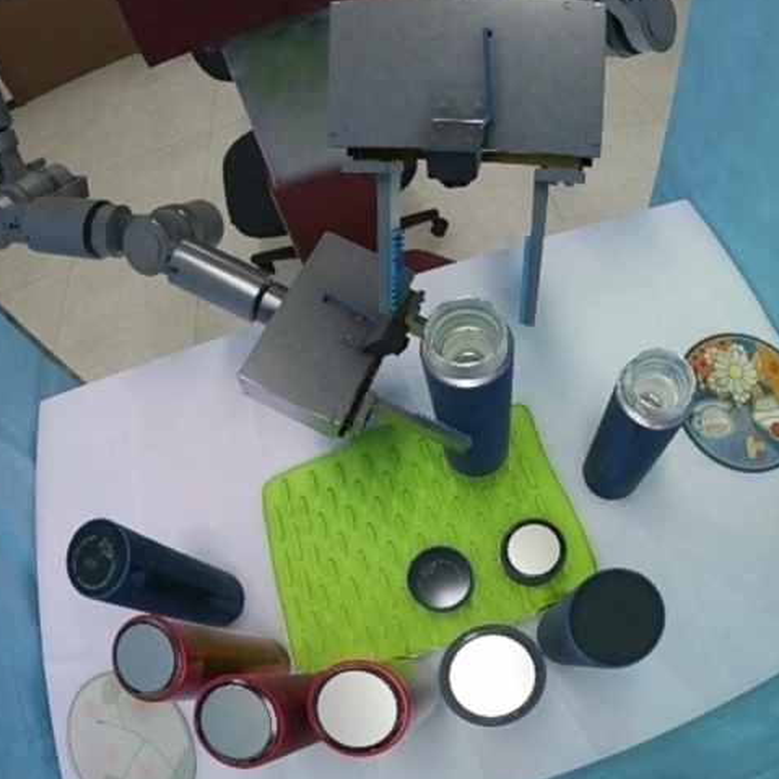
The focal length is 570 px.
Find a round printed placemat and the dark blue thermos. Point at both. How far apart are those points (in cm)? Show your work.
Round printed placemat: at (734, 420), depth: about 56.6 cm
Dark blue thermos: at (482, 402), depth: about 37.8 cm
Difference across the image: about 31.6 cm
Depth difference = 56.6 - 37.8 = 18.8 cm
Straight-line distance = sqrt(difference across the image^2 + depth difference^2) = sqrt(31.6^2 + 18.8^2) = 36.8 cm
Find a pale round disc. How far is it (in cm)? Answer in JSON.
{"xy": [130, 742], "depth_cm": 45.4}
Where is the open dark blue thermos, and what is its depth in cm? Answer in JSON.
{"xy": [656, 392], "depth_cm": 42.8}
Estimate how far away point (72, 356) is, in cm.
169.5
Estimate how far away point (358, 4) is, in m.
0.258
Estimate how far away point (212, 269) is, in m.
0.421
